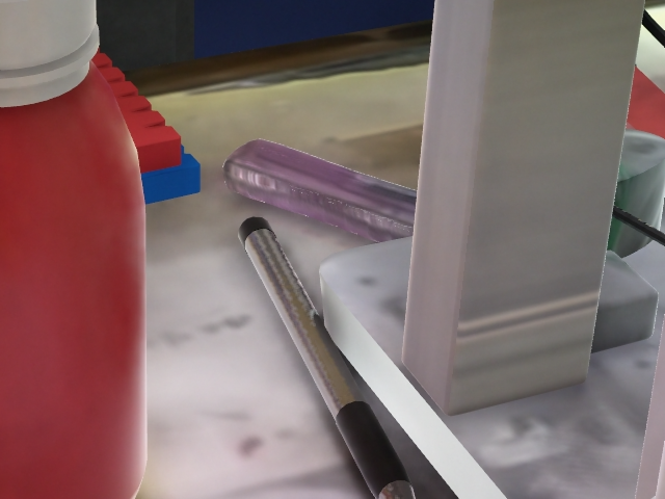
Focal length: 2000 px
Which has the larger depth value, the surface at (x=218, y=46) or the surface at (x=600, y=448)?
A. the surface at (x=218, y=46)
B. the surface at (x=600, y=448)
A.
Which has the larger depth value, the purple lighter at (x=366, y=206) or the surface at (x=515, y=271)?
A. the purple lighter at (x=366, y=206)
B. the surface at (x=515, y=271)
A.
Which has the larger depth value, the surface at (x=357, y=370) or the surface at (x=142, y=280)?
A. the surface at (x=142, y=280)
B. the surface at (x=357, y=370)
B.
